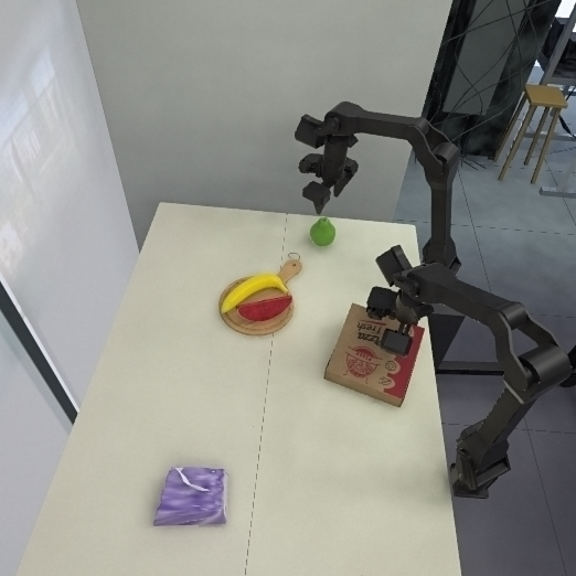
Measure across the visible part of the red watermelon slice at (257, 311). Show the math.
True span ≈ 12.8 cm
Edge pixels: (239, 315), (290, 305)
Apparent span = sqrt((290 - 239)^2 + (315 - 305)^2) = 52 px
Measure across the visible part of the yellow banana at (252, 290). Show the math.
True span ≈ 15.3 cm
Edge pixels: (225, 299), (281, 281)
Apparent span = sqrt((281 - 225)^2 + (299 - 281)^2) = 59 px
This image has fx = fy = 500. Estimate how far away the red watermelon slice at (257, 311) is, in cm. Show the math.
Depth = focal length * true span / apparent span = 500 * 12.8 / 52 = 123.1 cm
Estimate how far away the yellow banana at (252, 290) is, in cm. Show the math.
Depth = focal length * true span / apparent span = 500 * 15.3 / 59 = 129.7 cm
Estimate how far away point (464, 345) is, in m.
2.196
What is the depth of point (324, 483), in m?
0.981
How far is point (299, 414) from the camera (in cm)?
107.4
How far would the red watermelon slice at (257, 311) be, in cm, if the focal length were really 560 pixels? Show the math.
Depth = focal length * true span / apparent span = 560 * 12.8 / 52 = 137.8 cm
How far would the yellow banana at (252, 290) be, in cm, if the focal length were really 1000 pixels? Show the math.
Depth = focal length * true span / apparent span = 1000 * 15.3 / 59 = 259.3 cm
